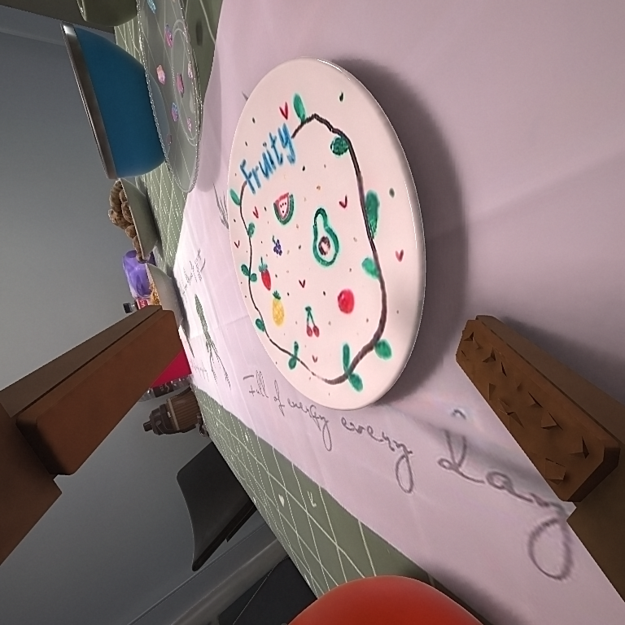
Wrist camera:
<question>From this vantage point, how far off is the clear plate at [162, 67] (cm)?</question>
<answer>21.9 centimeters</answer>
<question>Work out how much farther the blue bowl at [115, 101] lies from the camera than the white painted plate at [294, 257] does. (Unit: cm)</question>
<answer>10.1 centimeters</answer>
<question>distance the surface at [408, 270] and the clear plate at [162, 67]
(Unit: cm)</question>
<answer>29.0 centimeters</answer>
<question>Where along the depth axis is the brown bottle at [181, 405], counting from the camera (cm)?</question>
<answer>86.7 centimeters</answer>
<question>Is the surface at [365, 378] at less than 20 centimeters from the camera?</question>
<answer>yep</answer>
